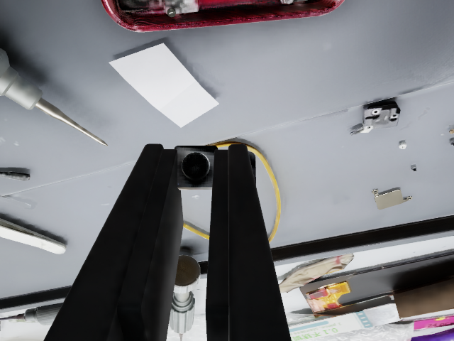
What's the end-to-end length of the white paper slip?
1.1 inches
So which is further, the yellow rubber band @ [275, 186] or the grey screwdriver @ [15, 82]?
the yellow rubber band
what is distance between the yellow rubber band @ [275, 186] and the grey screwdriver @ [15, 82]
4.0 inches
